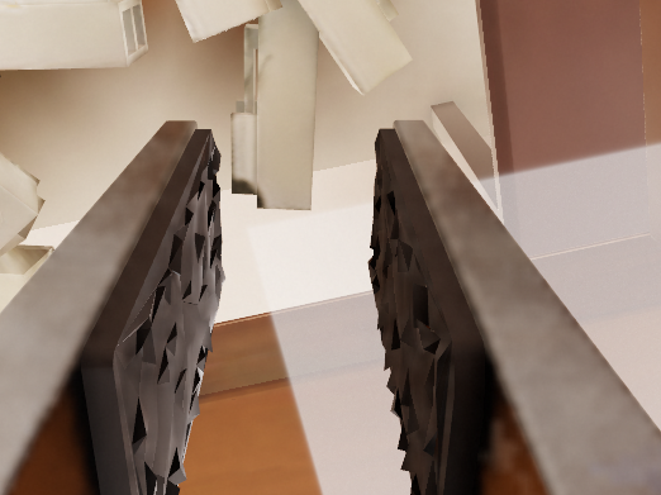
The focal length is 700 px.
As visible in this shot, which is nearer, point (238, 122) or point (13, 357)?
point (13, 357)

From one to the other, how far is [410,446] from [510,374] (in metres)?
0.02

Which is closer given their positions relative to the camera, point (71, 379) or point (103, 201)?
point (71, 379)

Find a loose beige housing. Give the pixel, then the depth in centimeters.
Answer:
[265, 169], 9.3 centimeters

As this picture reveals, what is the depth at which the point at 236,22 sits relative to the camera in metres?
0.08

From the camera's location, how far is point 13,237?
91 mm

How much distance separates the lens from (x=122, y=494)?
0.05m

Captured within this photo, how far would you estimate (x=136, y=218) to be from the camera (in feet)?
0.20

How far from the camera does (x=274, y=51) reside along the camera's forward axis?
87 mm

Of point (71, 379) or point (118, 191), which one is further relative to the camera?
point (118, 191)

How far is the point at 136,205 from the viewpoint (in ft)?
0.21

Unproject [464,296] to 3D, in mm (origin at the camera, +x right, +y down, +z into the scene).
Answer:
(10, 4, 50)

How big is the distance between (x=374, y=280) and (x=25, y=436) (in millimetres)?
59

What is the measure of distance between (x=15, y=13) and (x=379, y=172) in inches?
1.84

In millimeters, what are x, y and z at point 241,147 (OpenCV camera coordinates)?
(-12, -13, 93)

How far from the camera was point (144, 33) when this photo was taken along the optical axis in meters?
0.09

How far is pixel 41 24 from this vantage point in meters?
0.08

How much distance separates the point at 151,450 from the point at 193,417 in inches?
0.65
